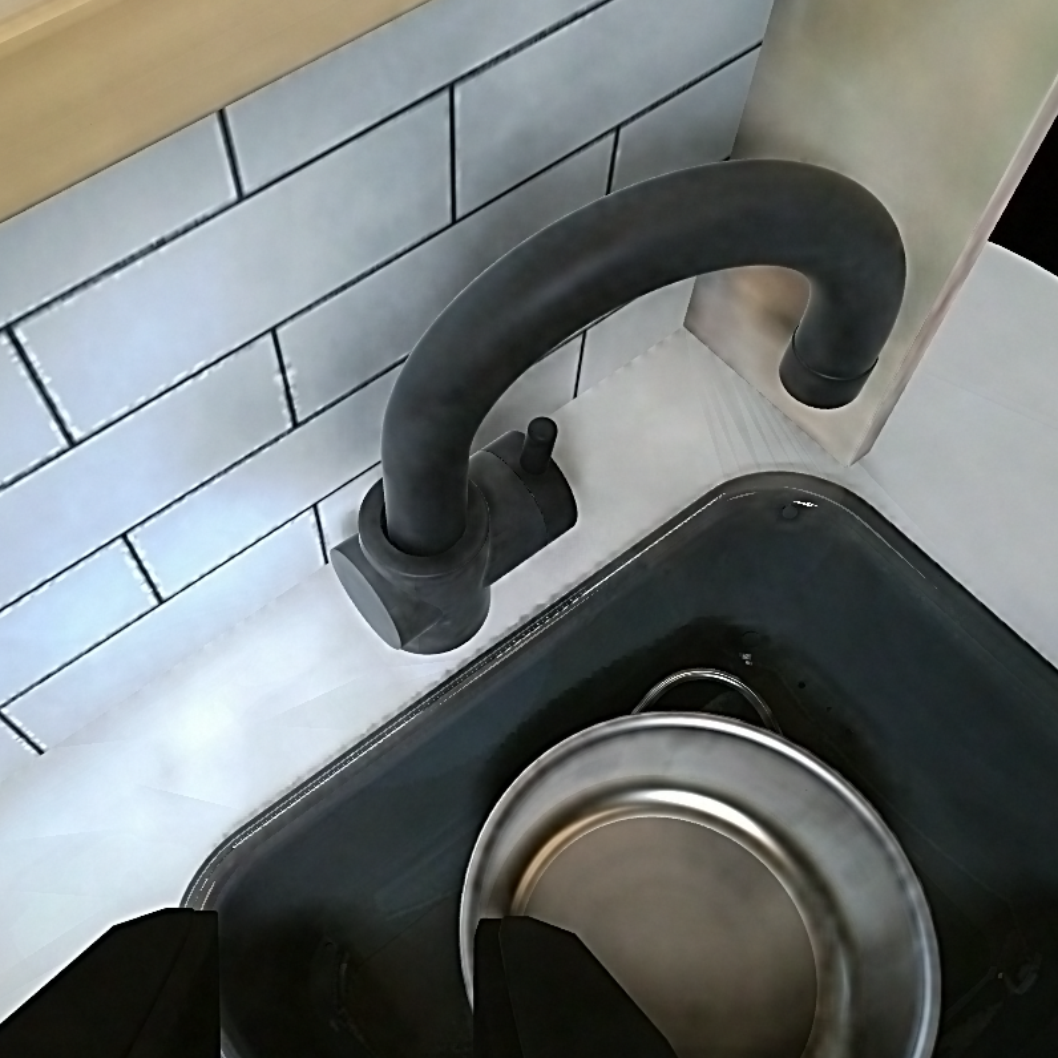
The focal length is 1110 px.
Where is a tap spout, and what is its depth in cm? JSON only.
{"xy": [499, 326], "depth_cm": 21.3}
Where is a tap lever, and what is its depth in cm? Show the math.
Position in the image: (520, 448)
Edge pixels: (513, 430), (576, 522)
Size in the image = sqrt((576 - 513)^2 + (522 - 430)^2) = 112 px
Physical size: about 3.1 cm
Distance from the camera = focal length * physical size / size in the image = 1110 * 3.1 / 112 = 30.7 cm
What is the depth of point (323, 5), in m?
0.055
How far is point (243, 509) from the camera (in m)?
0.283
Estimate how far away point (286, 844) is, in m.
0.296
